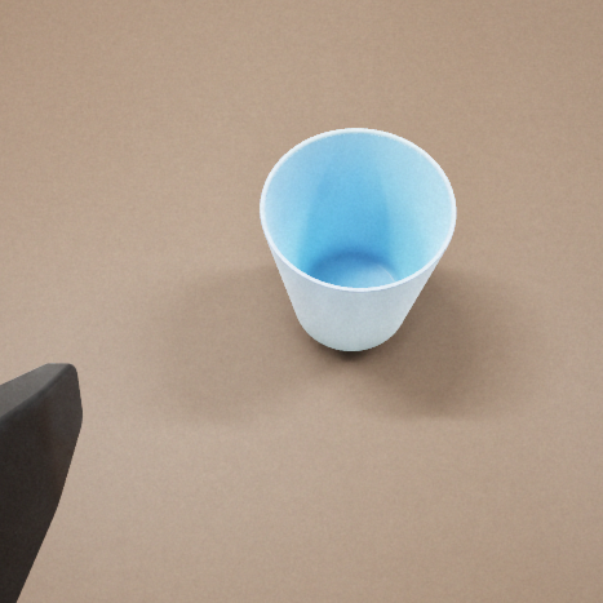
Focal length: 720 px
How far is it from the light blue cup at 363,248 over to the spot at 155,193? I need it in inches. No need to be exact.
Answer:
5
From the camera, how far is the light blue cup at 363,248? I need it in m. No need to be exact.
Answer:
0.36
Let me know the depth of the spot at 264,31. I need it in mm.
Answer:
437
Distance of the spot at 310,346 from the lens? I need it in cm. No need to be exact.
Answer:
34
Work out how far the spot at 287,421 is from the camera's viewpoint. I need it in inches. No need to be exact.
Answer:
13
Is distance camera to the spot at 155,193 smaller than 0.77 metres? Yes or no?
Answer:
Yes.
